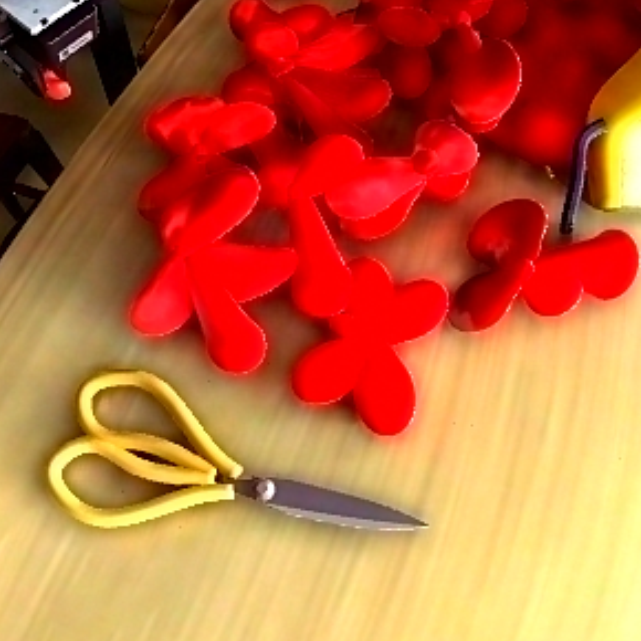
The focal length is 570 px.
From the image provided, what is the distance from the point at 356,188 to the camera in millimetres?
338

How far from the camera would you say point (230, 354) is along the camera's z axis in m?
0.312

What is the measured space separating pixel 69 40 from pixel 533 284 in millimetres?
307

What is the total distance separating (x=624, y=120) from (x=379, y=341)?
226mm

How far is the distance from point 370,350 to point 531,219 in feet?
0.442

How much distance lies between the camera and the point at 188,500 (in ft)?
0.937

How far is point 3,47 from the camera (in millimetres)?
287

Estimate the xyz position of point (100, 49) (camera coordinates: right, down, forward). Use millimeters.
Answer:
(-312, -385, 702)

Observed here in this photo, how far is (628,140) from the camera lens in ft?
1.187

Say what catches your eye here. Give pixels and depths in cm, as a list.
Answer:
- yellow handled scissors [290,494]: 29.1 cm
- red lobed decoration [617,261]: 34.5 cm

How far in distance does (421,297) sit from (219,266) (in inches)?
4.74

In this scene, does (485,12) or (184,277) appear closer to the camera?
(184,277)

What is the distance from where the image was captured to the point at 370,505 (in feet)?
0.948

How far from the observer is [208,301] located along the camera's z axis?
1.051 feet

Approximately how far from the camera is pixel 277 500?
0.951ft

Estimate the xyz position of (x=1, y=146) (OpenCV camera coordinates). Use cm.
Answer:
(-54.9, -28.8, 83.3)

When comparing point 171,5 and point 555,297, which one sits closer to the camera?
point 555,297

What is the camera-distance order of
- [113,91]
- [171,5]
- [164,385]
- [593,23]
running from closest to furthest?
[164,385]
[593,23]
[113,91]
[171,5]
